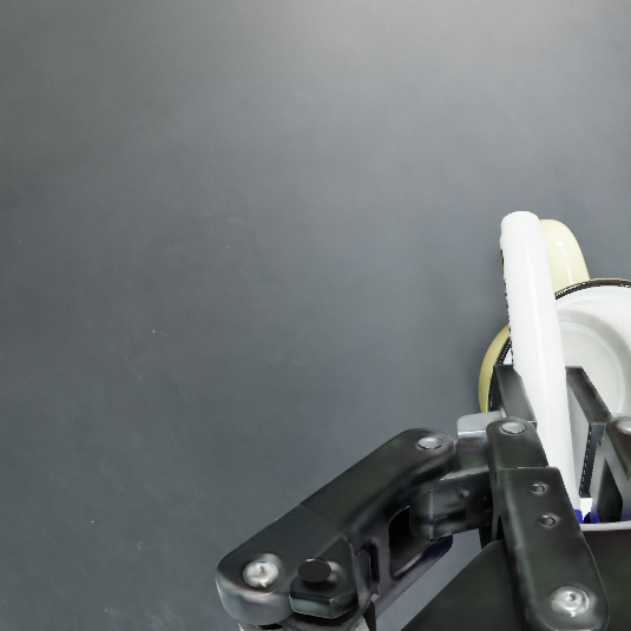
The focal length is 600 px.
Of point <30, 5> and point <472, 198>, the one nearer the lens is point <472, 198>.
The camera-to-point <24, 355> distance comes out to 33.4 cm.
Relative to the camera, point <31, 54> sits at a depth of 34.6 cm.
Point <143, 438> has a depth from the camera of 31.9 cm.
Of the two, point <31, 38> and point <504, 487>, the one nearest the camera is point <504, 487>.
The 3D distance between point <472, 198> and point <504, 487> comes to 22.9 cm.
